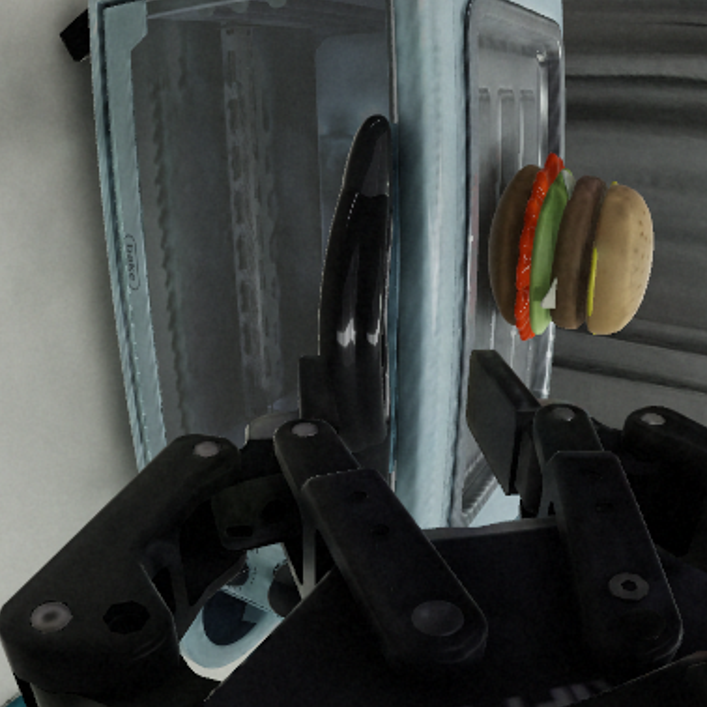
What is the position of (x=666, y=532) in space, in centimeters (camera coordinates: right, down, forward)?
(6.6, 3.8, 12.9)

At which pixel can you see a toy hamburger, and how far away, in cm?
(565, 262), 25.7 cm

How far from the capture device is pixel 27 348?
1.026ft

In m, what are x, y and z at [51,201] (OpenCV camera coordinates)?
(-0.151, -0.075, 0.308)

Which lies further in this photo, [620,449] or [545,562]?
[620,449]

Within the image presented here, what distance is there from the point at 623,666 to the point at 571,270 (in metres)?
0.207

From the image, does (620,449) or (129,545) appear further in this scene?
(620,449)

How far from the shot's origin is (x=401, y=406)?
0.250 metres

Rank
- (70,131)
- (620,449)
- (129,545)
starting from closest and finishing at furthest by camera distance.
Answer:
(129,545)
(620,449)
(70,131)

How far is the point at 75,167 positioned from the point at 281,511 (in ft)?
0.864

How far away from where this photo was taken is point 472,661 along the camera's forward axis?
72 mm

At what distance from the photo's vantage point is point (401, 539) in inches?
3.48

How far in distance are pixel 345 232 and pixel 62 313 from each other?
0.197 m

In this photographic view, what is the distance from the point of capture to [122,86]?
27.1 cm

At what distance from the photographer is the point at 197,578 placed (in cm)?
11.8

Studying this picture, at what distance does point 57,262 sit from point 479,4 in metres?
0.237

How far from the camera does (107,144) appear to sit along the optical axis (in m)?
0.288

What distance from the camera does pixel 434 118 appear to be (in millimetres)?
207
